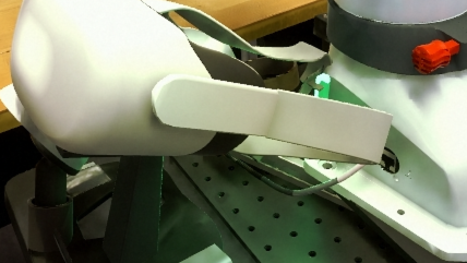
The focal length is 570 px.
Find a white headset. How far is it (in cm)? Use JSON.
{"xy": [115, 66], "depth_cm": 31.1}
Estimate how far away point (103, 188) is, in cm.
53.1
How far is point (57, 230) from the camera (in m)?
0.451
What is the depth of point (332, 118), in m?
0.364
